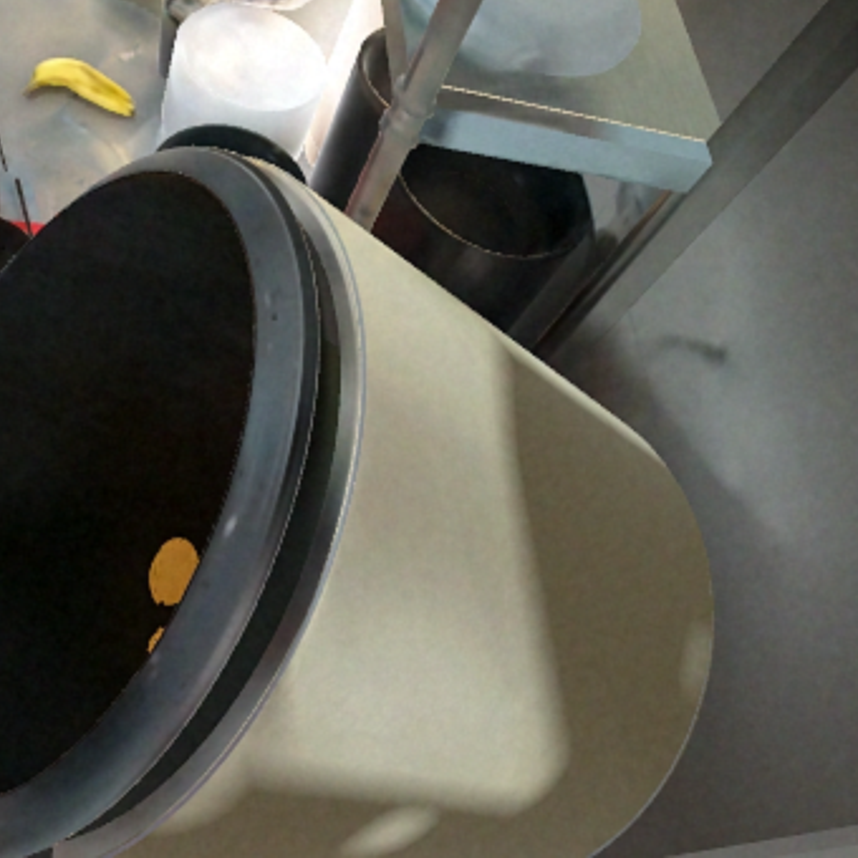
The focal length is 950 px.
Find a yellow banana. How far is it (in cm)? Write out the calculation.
Pixel: (82, 71)
Edges: (31, 73), (125, 92)
Apparent span = √((125 − 31)² + (92 − 73)²) = 96 px
Actual span ≈ 13.3 cm
Depth = focal length × actual span ÷ apparent span = 950 × 13.3 ÷ 96 = 131.6 cm
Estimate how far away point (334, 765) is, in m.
0.449
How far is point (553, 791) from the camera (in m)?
0.583
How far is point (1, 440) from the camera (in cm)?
71.1
